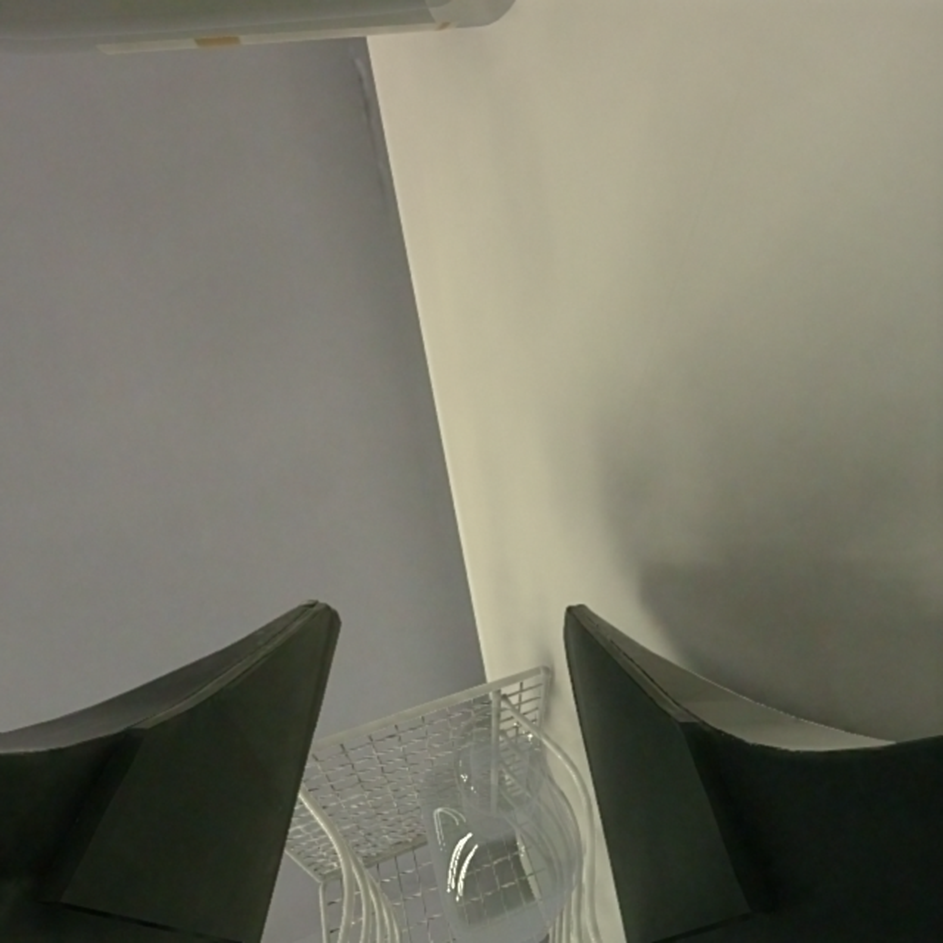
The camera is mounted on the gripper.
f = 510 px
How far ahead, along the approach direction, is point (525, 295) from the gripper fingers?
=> 9.1 centimeters.
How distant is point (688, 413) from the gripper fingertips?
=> 7.5 centimeters.
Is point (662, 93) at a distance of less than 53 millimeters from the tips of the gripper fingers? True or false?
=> False.
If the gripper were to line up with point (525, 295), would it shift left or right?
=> Right.
